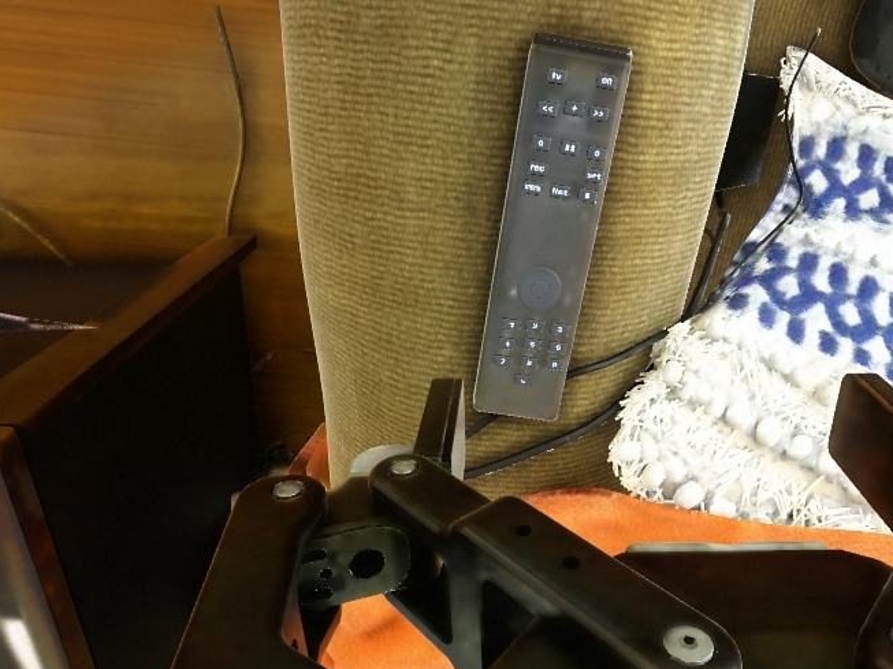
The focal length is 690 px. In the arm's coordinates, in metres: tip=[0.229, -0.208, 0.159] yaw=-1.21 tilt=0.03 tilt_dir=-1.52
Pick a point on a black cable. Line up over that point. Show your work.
Black cable: at (585, 431)
Where the gripper would land: (566, 233)
Offset right in the picture ≈ 0.015 m
Offset up in the picture ≈ -0.109 m
Picture right, in the arm's axes = (cos(yaw), sin(yaw)) = (cos(-1.21), sin(-1.21)) = (0.353, -0.936)
Picture up, in the arm's axes = (-sin(yaw), cos(yaw)) = (0.936, 0.353)
Move = offset right · picture right + offset up · picture up = 0.015 · (0.353, -0.936) + (-0.109) · (0.936, 0.353) = (-0.097, -0.053) m
Target = tip + move = (0.229, -0.208) + (-0.097, -0.053) = (0.132, -0.261) m
Length of the move = √((-0.097)² + (-0.053)²) = 0.111 m
Lined up before the move (within 0.02 m)? 0.111 ≥ 0.02, so no
